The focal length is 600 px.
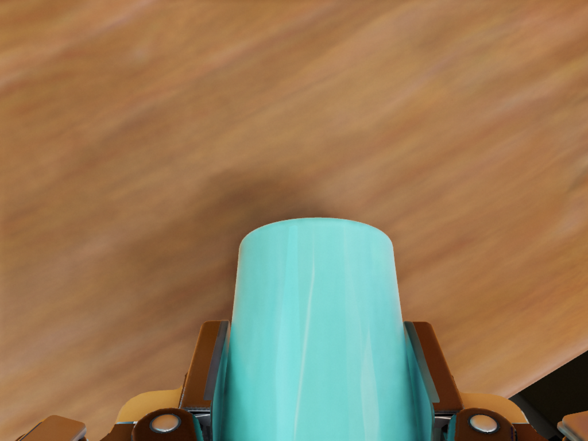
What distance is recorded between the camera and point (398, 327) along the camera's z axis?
13.6cm

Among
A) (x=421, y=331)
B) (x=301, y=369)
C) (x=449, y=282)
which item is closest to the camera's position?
(x=301, y=369)

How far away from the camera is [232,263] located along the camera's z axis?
170 millimetres

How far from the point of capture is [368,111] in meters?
0.166

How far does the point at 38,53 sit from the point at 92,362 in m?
0.084

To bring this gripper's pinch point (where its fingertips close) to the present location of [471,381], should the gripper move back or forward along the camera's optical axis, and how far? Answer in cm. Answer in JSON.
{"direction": "forward", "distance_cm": 5.3}

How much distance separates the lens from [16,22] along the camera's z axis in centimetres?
13.7

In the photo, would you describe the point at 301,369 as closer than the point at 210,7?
Yes

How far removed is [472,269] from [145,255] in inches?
4.02

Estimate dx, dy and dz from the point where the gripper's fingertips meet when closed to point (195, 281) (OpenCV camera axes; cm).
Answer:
(-3.3, -1.7, 1.3)

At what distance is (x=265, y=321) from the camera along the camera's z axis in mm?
130

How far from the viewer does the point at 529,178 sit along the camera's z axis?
18.8 centimetres

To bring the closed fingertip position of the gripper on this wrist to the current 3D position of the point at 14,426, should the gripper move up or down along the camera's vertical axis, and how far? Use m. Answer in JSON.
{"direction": "down", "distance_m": 0.024}

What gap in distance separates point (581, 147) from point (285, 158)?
0.316 ft

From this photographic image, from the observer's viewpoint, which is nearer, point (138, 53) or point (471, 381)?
point (138, 53)

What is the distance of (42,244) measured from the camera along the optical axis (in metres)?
0.154

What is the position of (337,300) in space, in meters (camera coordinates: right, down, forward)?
(0.009, 0.017, 0.128)

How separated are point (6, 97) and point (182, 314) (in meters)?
0.073

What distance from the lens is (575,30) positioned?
17.5 centimetres

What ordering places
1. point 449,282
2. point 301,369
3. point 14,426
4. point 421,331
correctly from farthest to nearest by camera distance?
point 449,282, point 14,426, point 421,331, point 301,369

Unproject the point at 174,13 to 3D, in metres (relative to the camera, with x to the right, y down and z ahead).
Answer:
(-0.029, -0.050, 0.145)

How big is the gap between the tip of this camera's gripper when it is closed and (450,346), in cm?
6.6

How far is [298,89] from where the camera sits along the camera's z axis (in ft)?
0.522

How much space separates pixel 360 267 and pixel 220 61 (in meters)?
0.063

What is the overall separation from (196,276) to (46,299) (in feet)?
0.130

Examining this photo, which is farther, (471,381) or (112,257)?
(471,381)

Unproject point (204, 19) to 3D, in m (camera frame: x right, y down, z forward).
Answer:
(-0.022, -0.049, 0.147)
